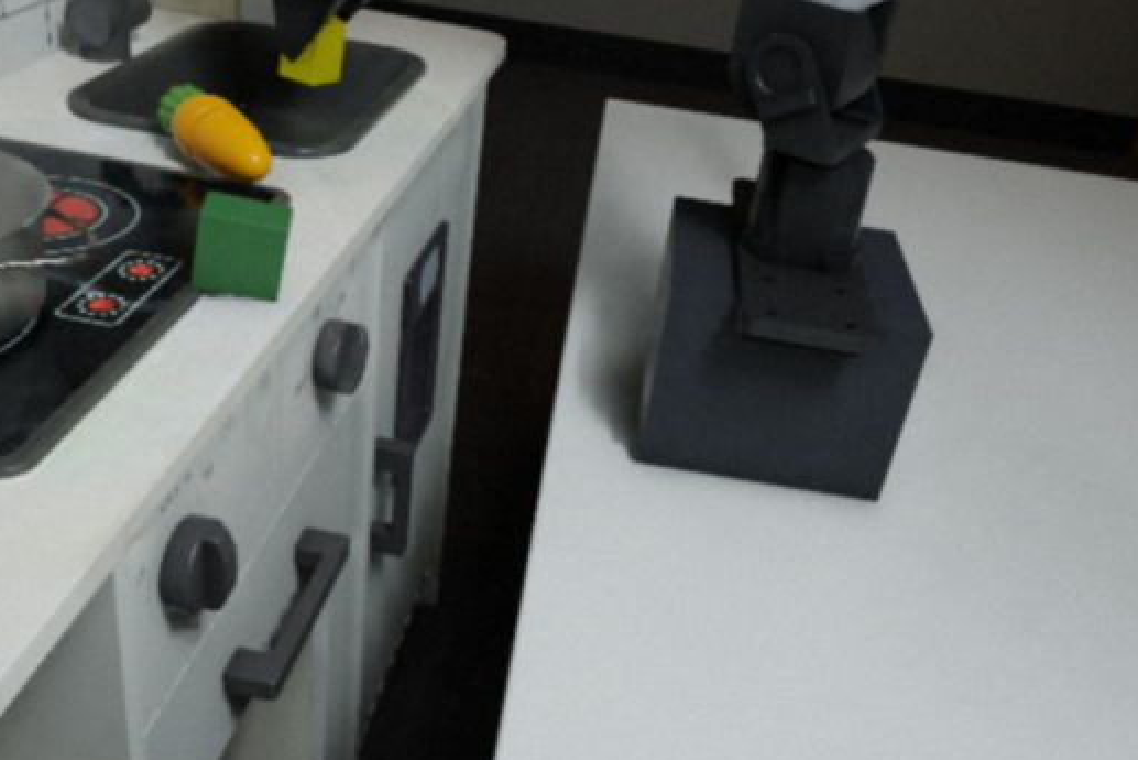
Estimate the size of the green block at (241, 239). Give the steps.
Actual span ≈ 4.5 cm
Edge pixels: (232, 295), (248, 198)
Span in pixels = √((248 - 232)² + (295 - 198)²) = 98 px
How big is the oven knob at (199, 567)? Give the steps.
Actual span ≈ 3.9 cm
Edge pixels: (191, 614), (209, 517)
Span in pixels = √((209 - 191)² + (614 - 517)²) = 99 px
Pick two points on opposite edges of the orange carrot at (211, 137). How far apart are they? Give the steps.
Actual span ≈ 3.6 cm
Edge pixels: (191, 158), (237, 112)
Span in pixels = √((237 - 191)² + (158 - 112)²) = 65 px
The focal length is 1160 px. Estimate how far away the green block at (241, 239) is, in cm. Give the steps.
Depth = focal length × actual span / span in pixels = 1160 × 4.5 / 98 = 53.3 cm
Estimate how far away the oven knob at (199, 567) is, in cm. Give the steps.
Depth = focal length × actual span / span in pixels = 1160 × 3.9 / 99 = 45.7 cm
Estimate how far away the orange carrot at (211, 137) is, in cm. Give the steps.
Depth = focal length × actual span / span in pixels = 1160 × 3.6 / 65 = 64.2 cm
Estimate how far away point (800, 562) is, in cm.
60.9
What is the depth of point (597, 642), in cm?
53.7
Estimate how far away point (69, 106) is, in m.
0.701
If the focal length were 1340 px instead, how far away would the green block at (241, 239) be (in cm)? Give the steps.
Depth = focal length × actual span / span in pixels = 1340 × 4.5 / 98 = 61.5 cm
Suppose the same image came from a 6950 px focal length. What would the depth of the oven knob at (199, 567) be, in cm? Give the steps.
Depth = focal length × actual span / span in pixels = 6950 × 3.9 / 99 = 273.8 cm
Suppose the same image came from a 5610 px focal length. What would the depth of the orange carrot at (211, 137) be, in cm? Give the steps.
Depth = focal length × actual span / span in pixels = 5610 × 3.6 / 65 = 310.7 cm
